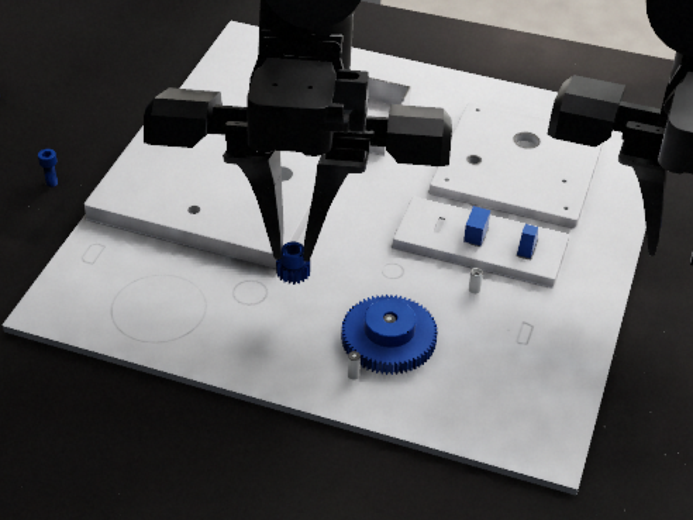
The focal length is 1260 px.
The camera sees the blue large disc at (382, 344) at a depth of 80.7 centimetres.
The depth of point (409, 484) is 75.1 centimetres.
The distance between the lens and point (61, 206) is 92.3 centimetres.
